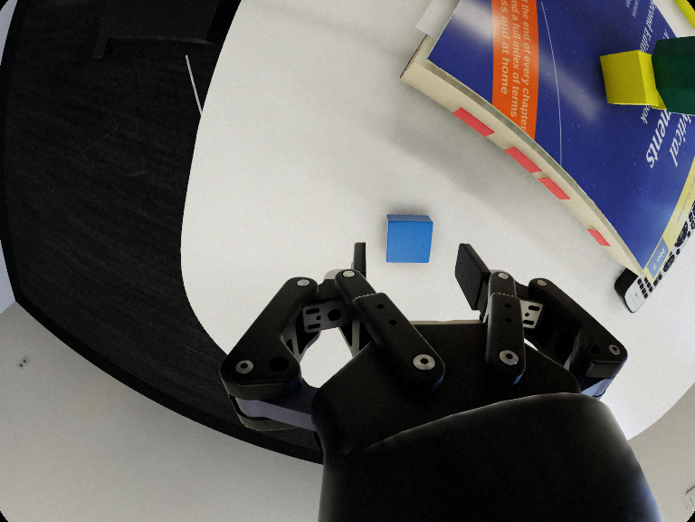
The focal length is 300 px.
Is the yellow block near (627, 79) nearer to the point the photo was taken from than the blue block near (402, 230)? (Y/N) Y
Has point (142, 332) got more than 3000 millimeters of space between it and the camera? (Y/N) N
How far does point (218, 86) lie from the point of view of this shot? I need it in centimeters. 15.8 centimeters
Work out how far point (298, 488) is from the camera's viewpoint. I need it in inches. 56.9 inches
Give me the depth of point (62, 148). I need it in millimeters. 867 millimeters
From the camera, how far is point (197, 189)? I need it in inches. 7.5 inches
